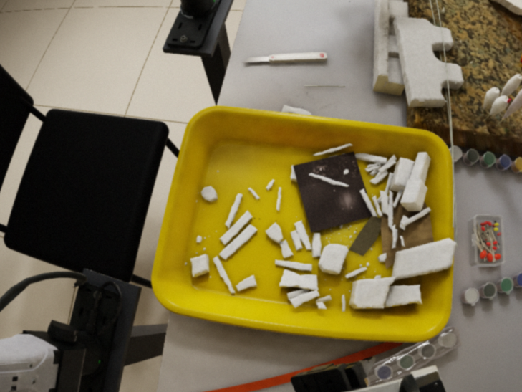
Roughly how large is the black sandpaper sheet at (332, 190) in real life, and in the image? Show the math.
Actual size ≈ 10.1 cm
Opposite edges: (324, 158), (341, 224)
Size in pixels = √((341 - 324)² + (224 - 158)²) = 68 px
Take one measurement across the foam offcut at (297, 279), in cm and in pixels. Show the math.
Actual size ≈ 4.8 cm
Opposite edges: (281, 278), (317, 281)
Size in pixels = √((317 - 281)² + (281 - 278)²) = 36 px
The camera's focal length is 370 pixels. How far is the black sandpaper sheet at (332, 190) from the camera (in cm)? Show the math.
Distance = focal length · actual size / size in pixels = 370 · 10.1 / 68 = 55.0 cm
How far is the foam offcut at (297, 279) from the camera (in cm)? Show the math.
Distance = focal length · actual size / size in pixels = 370 · 4.8 / 36 = 49.3 cm
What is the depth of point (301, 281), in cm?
47.8
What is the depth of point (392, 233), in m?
0.49
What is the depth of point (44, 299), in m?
1.20
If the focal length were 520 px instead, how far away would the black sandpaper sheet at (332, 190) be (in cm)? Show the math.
Distance = focal length · actual size / size in pixels = 520 · 10.1 / 68 = 77.2 cm
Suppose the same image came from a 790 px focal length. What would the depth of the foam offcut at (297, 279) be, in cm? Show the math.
Distance = focal length · actual size / size in pixels = 790 · 4.8 / 36 = 105.3 cm
